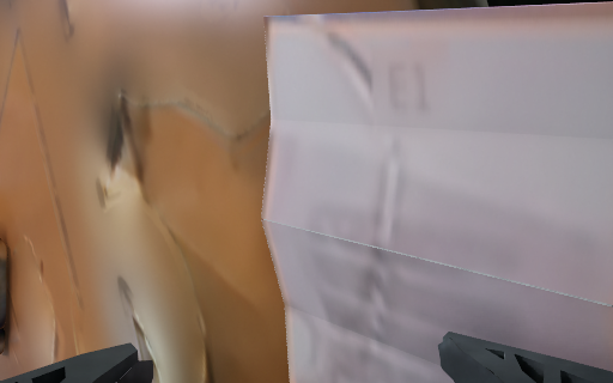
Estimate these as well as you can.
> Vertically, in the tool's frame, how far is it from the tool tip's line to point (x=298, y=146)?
Up 3.4cm
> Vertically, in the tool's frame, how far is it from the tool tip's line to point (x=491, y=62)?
Up 5.6cm
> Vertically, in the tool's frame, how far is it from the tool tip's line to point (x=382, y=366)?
Down 1.7cm
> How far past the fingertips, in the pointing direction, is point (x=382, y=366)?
3.0cm
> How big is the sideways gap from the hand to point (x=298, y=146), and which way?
Right 0.1cm
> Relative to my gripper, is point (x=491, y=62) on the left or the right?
Right
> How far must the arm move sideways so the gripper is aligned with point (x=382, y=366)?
Right 2.1cm
